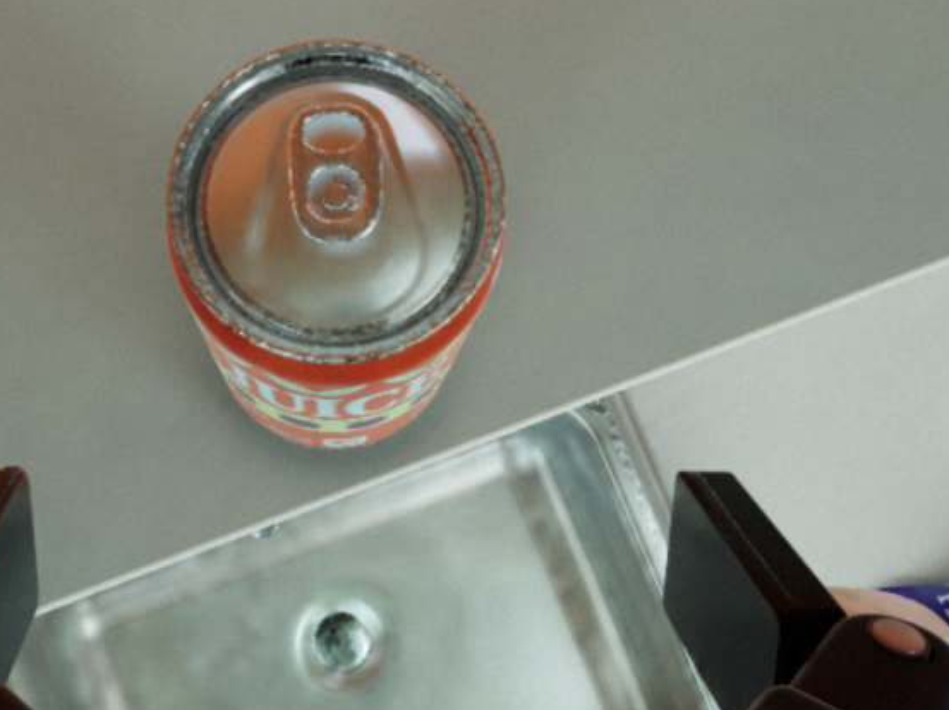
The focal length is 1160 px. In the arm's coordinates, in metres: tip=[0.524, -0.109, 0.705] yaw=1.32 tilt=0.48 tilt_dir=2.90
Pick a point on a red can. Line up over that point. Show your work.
Red can: at (376, 280)
Spot straight below the gripper: (319, 522)
Offset right in the image ≈ 0.005 m
Offset up in the image ≈ 0.033 m
Image right, in the arm's axes = (cos(yaw), sin(yaw)) = (cos(1.32), sin(1.32)) = (0.248, 0.969)
Image up, in the arm's axes = (-sin(yaw), cos(yaw)) = (-0.969, 0.248)
Move = offset right * image right + offset up * image up = 0.005 * (0.248, 0.969) + 0.033 * (-0.969, 0.248) = (-0.031, 0.013) m
Target = tip + move = (0.524, -0.109) + (-0.031, 0.013) = (0.493, -0.096) m
Distance to move = sqrt((-0.031)^2 + 0.013^2) = 0.034 m
Already lined up (within 0.02 m)? 0.034 >= 0.02, so no
